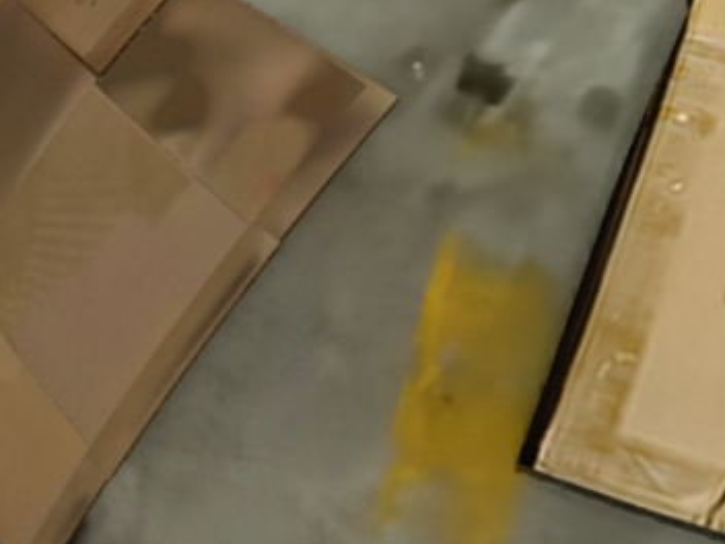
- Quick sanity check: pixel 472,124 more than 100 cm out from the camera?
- no
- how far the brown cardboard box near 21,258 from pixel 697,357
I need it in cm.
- 53.8 cm
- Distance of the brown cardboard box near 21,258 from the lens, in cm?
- 60.9 cm
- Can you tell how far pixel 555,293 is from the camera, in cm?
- 44.4 cm
